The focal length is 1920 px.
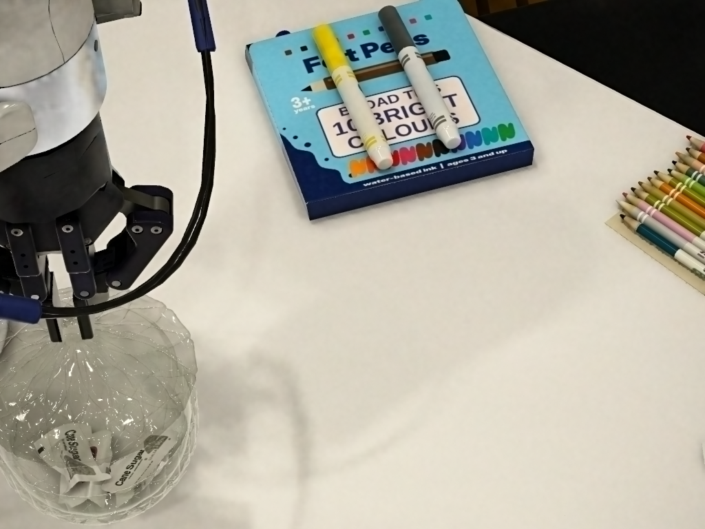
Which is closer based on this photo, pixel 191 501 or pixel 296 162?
pixel 191 501

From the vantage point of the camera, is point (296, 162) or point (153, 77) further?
point (153, 77)

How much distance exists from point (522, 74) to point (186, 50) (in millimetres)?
245

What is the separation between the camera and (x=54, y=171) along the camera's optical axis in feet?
3.008

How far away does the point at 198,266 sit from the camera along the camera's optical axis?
1264 mm

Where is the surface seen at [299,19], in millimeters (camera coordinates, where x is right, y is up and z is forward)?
(-39, 181, 1415)

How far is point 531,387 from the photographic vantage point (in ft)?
3.908

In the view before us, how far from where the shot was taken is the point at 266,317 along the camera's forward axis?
4.052ft

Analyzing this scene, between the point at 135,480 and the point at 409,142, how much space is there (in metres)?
0.321

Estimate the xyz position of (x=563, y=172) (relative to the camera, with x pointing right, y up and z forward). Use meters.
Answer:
(0.144, 0.063, 1.307)

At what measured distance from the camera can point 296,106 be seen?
4.368 feet

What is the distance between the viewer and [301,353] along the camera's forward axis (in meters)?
1.215

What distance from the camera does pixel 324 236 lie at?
50.30 inches

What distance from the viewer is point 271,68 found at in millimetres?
1358

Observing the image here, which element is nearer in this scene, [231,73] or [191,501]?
[191,501]

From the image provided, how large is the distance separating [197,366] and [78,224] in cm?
25.7

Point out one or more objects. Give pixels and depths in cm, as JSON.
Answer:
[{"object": "yellow marker", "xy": [366, 130], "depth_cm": 129.4}, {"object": "pink pencil", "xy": [688, 235], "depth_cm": 125.5}, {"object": "teal pencil", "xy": [690, 261], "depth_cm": 124.1}, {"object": "ochre pencil", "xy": [665, 197], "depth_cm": 127.7}]

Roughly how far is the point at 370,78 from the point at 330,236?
0.436ft
